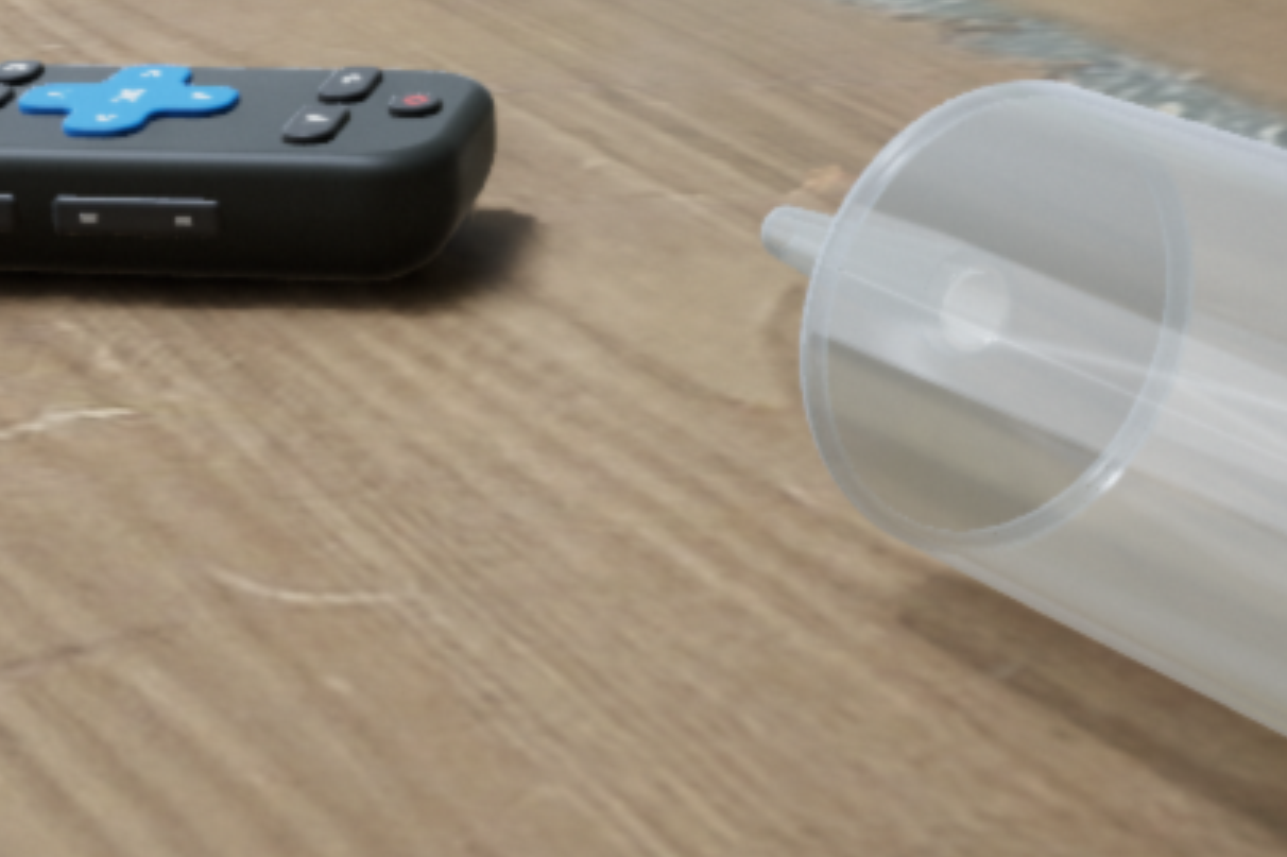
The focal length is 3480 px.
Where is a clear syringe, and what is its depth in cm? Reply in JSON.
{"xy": [1199, 307], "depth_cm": 28.4}
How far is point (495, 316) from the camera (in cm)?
41.3
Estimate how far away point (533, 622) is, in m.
0.33
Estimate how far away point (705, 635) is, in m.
0.33
